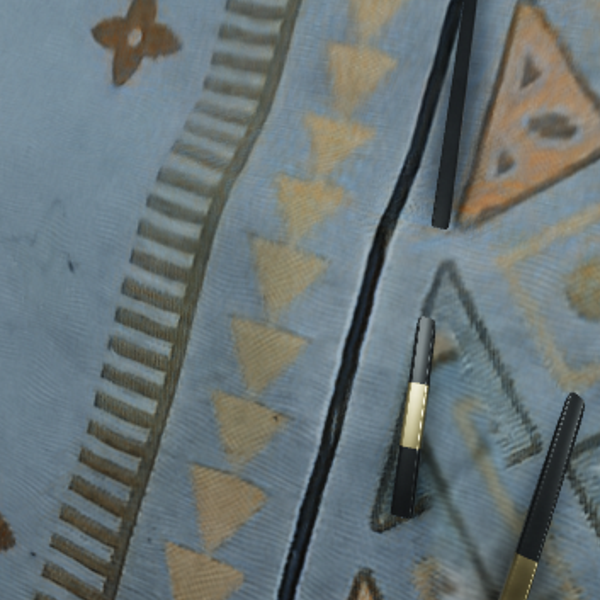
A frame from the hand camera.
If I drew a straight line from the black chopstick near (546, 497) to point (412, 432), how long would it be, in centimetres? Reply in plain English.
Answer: The direct distance between the black chopstick near (546, 497) and point (412, 432) works out to 4.2 centimetres.
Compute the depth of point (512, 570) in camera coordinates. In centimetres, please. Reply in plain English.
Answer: Point (512, 570) sits 16.9 centimetres from the camera.
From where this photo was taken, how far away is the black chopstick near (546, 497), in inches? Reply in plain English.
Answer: The black chopstick near (546, 497) sits 6.6 inches from the camera.
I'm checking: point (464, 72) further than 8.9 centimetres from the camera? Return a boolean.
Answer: true
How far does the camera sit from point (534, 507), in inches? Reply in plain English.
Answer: From the viewpoint of this photo, point (534, 507) is 6.6 inches away.
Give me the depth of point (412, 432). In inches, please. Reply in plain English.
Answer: The distance from the camera to point (412, 432) is 7.1 inches.
